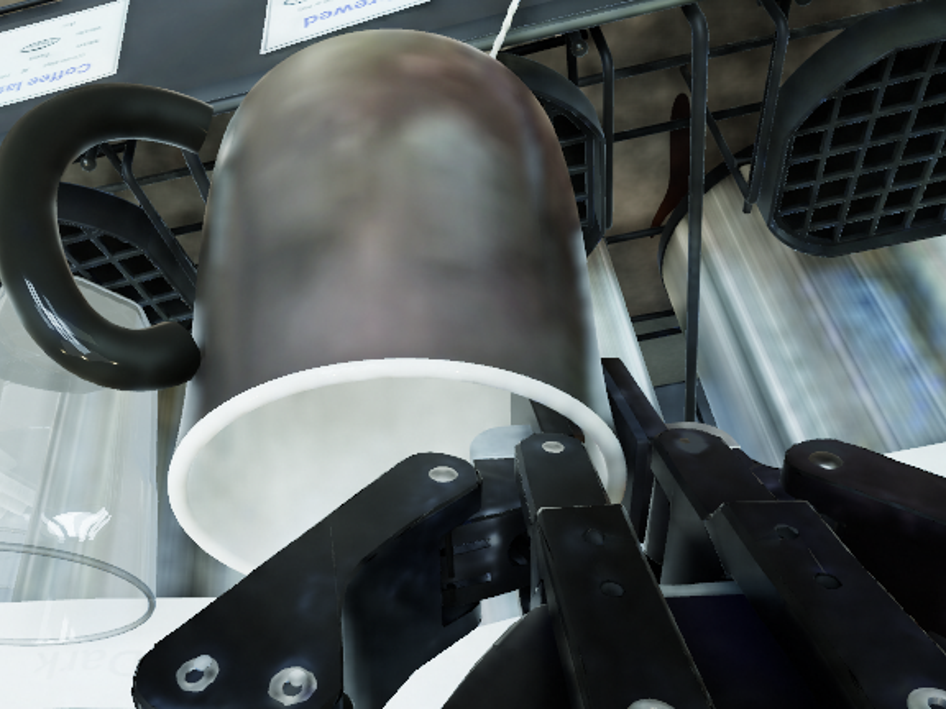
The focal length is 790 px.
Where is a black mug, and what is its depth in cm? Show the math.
Location: (459, 199)
Edge pixels: (44, 351), (584, 249)
Apparent span = √((584 - 44)² + (351 - 249)²) = 550 px
Physical span ≈ 9.6 cm
Distance = focal length × physical span / apparent span = 790 × 9.6 / 550 = 13.8 cm
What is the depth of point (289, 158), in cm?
14.7
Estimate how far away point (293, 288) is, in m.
0.127
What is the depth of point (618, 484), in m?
0.137
